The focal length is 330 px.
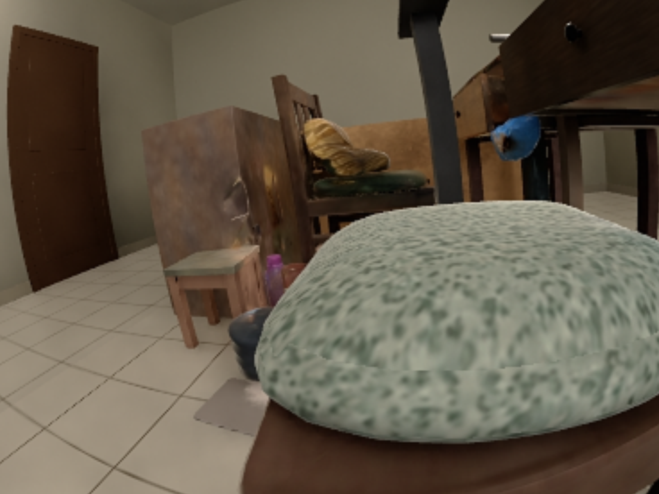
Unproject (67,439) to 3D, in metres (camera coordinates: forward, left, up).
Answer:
(0.555, 0.649, -0.513)

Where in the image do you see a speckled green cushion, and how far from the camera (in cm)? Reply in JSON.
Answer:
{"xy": [484, 358], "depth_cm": 10.3}

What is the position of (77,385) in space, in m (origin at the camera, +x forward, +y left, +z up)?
(0.791, 0.798, -0.474)

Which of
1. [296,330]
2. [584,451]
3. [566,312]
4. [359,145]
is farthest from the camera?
[359,145]

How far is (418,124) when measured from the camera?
1.695 meters

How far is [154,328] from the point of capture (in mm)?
1234

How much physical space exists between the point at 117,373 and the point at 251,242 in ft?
2.249

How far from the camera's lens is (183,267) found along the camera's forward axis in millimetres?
996

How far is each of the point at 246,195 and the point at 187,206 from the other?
257mm

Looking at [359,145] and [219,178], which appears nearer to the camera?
[219,178]

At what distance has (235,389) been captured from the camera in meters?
0.821

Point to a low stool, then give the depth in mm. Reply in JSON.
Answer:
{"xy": [213, 271], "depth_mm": 965}

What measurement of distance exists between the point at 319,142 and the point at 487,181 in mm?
1092

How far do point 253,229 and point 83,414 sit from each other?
0.882 meters

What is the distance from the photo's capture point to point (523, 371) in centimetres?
9.5

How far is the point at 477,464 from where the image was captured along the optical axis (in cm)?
9.0

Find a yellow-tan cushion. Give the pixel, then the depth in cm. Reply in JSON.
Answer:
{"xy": [328, 151], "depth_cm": 112.5}

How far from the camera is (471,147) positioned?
4.607 feet

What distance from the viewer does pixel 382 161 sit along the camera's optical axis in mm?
1016
